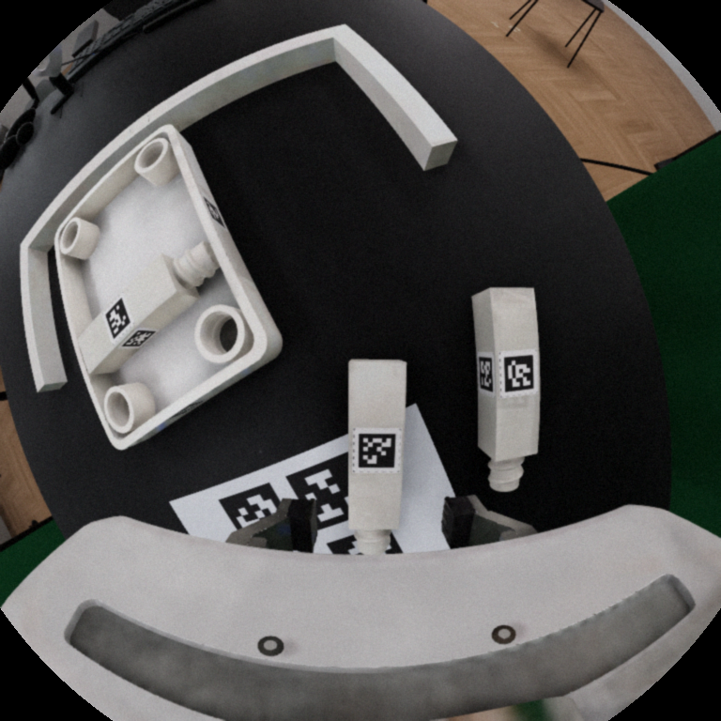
Query: Given the surface at (x=520, y=426) and the surface at (x=432, y=233), return the one closer to the camera.
Result: the surface at (x=520, y=426)
Query: Given the white desk leg at pixel (x=505, y=402) and the surface at (x=274, y=325), return the one closer to the camera.
Result: the white desk leg at pixel (x=505, y=402)
Query: In the actual world, the white desk leg at pixel (x=505, y=402) is how far from the white rectangular slab at pixel (x=108, y=244) in cm?
Result: approximately 31.7 centimeters
Query: How far away does the white rectangular slab at pixel (x=108, y=244) sit from the point where this was shot in cm?
Result: approximately 17.7 centimeters
Query: Depth reading at the surface at (x=410, y=546) in cm?
Result: approximately 19.1 centimeters
